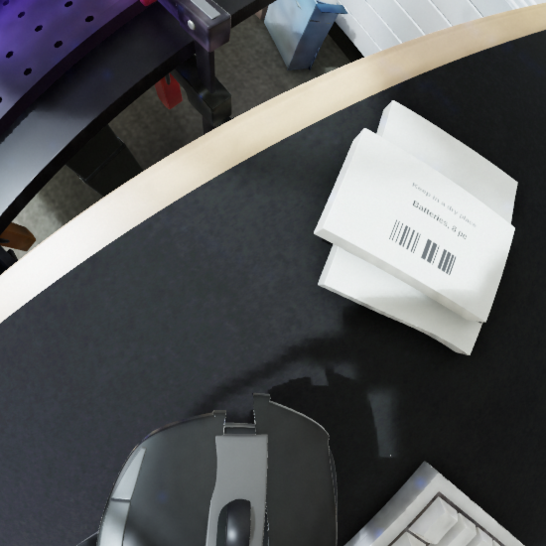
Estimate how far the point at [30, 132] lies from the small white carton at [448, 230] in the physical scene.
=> ~233 millimeters
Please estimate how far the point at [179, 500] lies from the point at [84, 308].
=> ~110 millimeters
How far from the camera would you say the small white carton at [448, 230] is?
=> ~152 millimeters
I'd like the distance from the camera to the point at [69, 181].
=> ~872 millimeters
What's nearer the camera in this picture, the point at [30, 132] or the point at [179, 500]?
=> the point at [179, 500]
